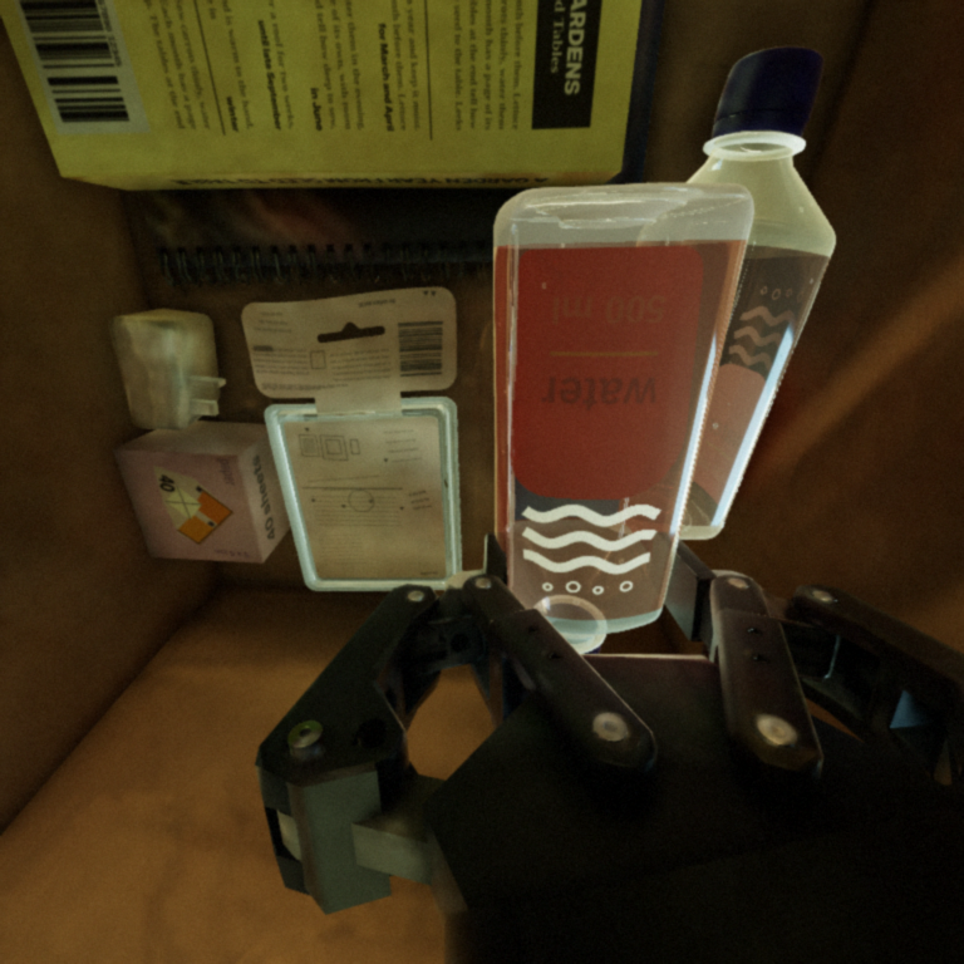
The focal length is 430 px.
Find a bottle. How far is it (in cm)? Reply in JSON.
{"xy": [583, 345], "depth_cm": 10.4}
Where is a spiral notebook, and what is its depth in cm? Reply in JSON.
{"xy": [433, 232], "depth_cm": 18.9}
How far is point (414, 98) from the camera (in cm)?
14.4
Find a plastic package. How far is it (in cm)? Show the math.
Pixel: (404, 526)
Edges: (271, 447), (457, 437)
Apparent size = sqrt((457 - 271)^2 + (447 - 437)^2) = 186 px
Physical size ≈ 9.9 cm
Depth = focal length * physical size / apparent size = 430 * 9.9 / 186 = 22.9 cm
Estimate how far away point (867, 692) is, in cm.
10.4
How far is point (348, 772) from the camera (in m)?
0.065
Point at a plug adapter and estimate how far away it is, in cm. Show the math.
Pixel: (160, 390)
Edges: (156, 309), (184, 429)
Apparent size = sqrt((184 - 156)^2 + (429 - 309)^2) = 123 px
Physical size ≈ 5.6 cm
Depth = focal length * physical size / apparent size = 430 * 5.6 / 123 = 19.6 cm
